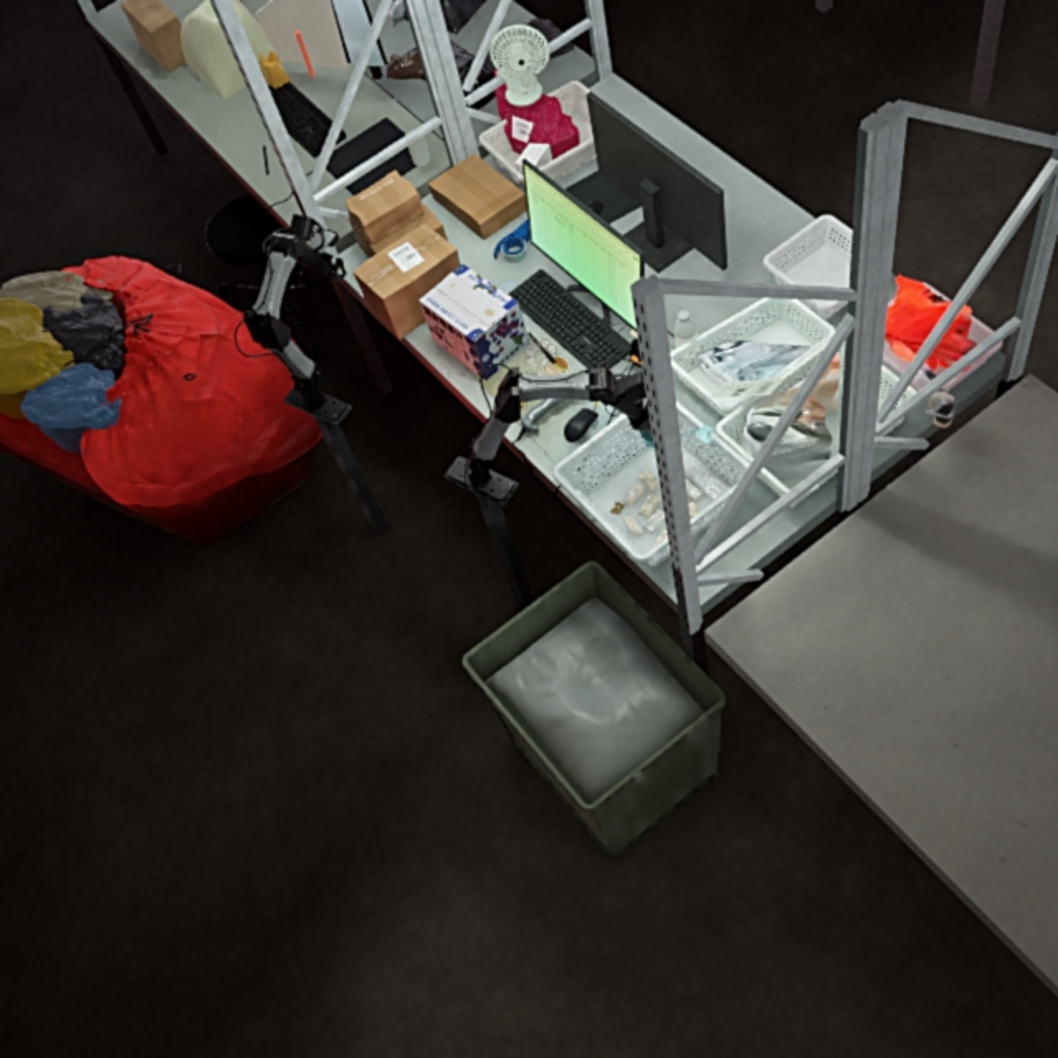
If I'm looking through this camera, how far away is the black computer monitor located at <590, 250>? (Unit: m) Answer: Maybe 3.75 metres.
Camera-to-cardboard case located at <471, 338> range? (Unit: m) Answer: I'd estimate 3.75 metres.
Give your best guess for how wide the brown parcel box located at <491, 190> is. (Unit: m) Answer: Maybe 0.21 metres.
At what distance from the camera does the bin located at <681, 782> appear? (Unit: m) Answer: 3.77 metres.
